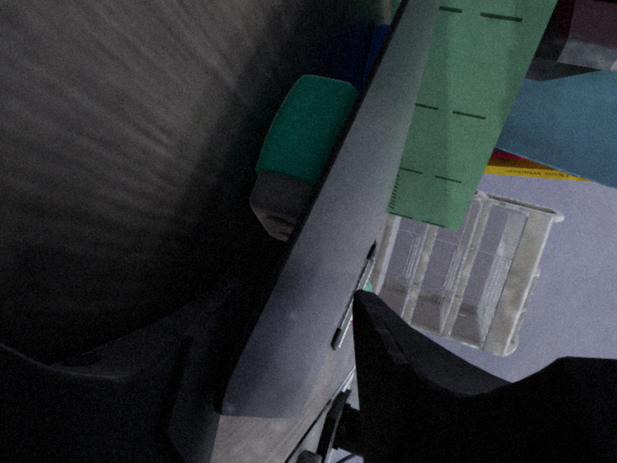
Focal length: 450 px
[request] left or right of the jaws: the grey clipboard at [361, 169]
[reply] Right.
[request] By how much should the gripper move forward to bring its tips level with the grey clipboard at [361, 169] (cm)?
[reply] Roughly 4.1 cm.
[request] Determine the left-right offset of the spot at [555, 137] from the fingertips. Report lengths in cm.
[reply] Right: 20.4 cm.
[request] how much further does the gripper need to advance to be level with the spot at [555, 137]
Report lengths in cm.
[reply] Roughly 23.6 cm.
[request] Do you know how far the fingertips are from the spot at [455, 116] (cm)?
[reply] Roughly 24.6 cm.
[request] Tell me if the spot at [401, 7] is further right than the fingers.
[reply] Yes.
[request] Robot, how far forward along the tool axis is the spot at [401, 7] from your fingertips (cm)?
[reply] Roughly 5.4 cm.
